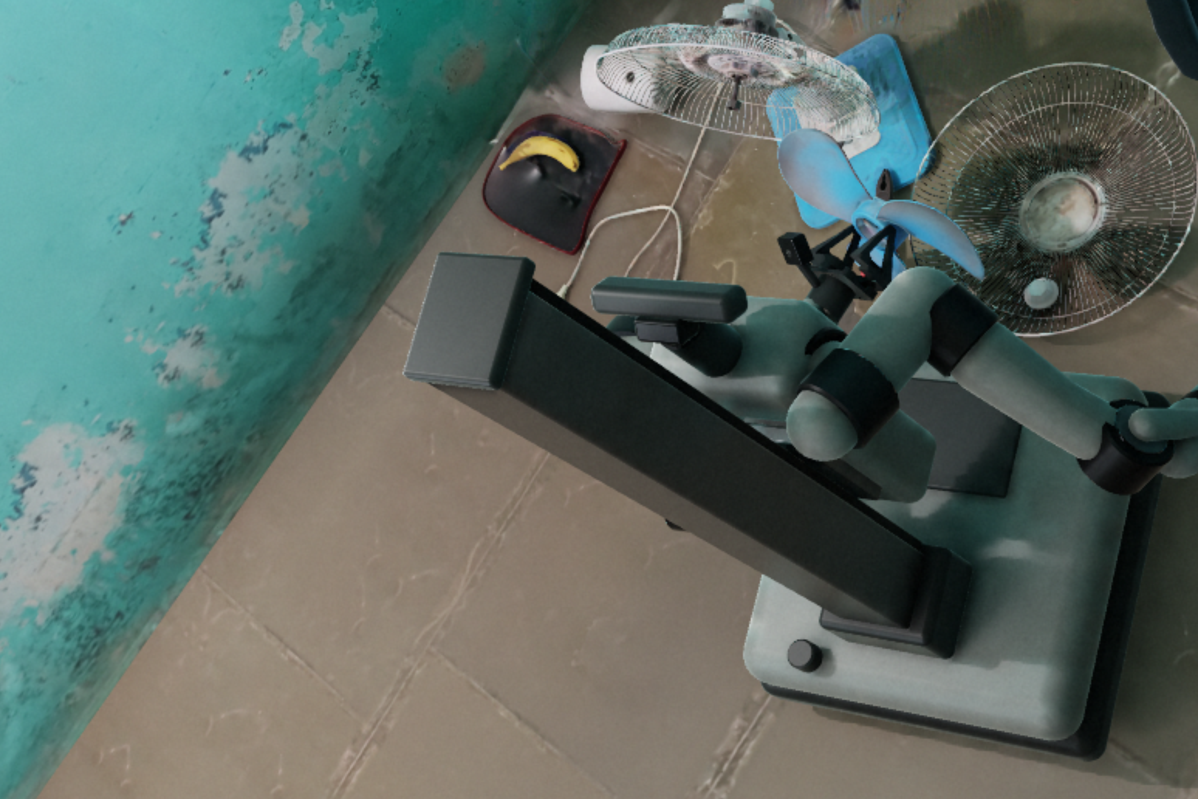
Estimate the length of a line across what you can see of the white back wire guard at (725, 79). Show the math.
Actual size ≈ 40.6 cm
Opposite edges: (600, 54), (878, 110)
Size in pixels = √((878 − 600)² + (110 − 54)²) = 284 px
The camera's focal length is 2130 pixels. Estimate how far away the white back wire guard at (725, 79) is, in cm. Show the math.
Distance = focal length × actual size ÷ size in pixels = 2130 × 40.6 ÷ 284 = 304.5 cm
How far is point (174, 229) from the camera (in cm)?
337.9
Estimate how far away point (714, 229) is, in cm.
338.6
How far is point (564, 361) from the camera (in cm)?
202.9
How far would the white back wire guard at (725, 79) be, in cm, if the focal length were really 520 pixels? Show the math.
Distance = focal length × actual size ÷ size in pixels = 520 × 40.6 ÷ 284 = 74.3 cm
